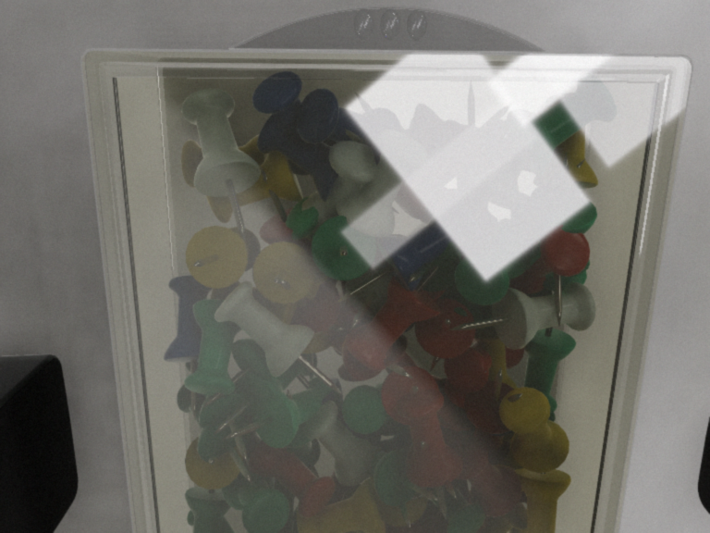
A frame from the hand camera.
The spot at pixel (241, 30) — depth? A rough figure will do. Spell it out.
nine centimetres

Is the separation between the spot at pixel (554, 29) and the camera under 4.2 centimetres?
nope

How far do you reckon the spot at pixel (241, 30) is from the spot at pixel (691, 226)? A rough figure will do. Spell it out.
eight centimetres

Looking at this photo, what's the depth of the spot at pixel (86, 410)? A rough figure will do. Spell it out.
eleven centimetres

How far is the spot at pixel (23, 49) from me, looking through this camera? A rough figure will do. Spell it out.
nine centimetres

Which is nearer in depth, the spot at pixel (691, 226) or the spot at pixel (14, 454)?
the spot at pixel (14, 454)

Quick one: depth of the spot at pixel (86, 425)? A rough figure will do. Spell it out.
eleven centimetres

